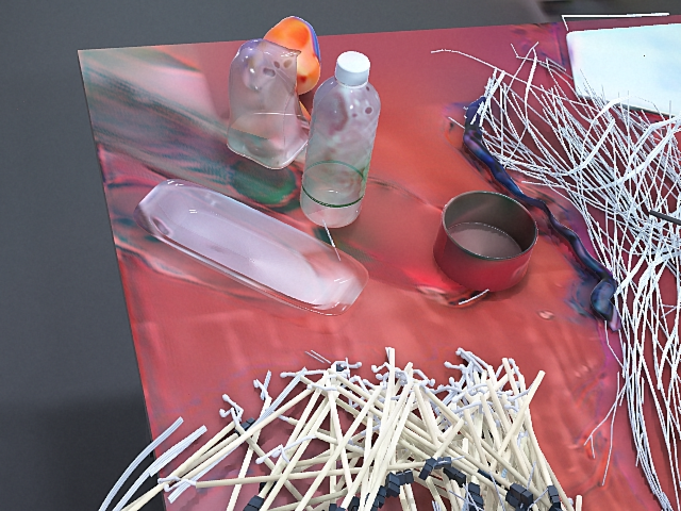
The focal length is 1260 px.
1. How far apart are the translucent tray at x=211, y=233 and the spot at x=599, y=401 in real space, point to point (centimetres)? No need to be exact. Leave out the unit.
42
2. Estimate the distance from the camera to the translucent tray at x=211, y=233. Report lengths in centimetres. No need to be exact. Leave out the unit.
129
3. Along the viewing direction, how far away is the clear water bottle at x=342, y=167 (centimetres)? No need to be exact. Leave out the unit.
125
4. How long would a straight line from the translucent container at x=261, y=72 to the clear water bottle at x=342, y=167 be (centimetres)? No need to be exact. Leave out the unit.
14
5. Work out how far the dark blue strip at x=602, y=299 is from the camera's viewpoint. Report lengths in centimetres. No need to be exact. Leave out the unit.
128
